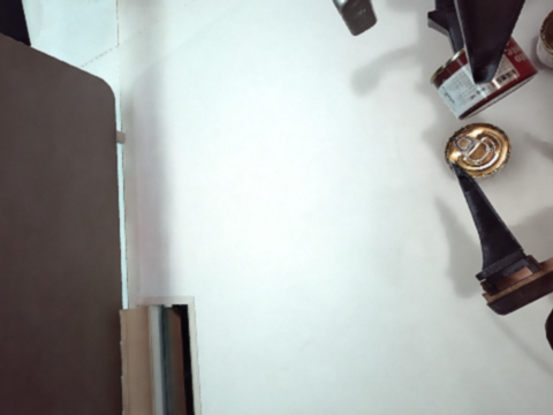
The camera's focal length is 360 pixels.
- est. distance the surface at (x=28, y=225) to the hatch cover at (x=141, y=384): 31.1 centimetres
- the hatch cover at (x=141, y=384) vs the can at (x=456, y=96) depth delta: 31.2 centimetres
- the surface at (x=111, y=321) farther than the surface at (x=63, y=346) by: 7.9 centimetres
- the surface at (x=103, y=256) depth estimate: 59.0 centimetres
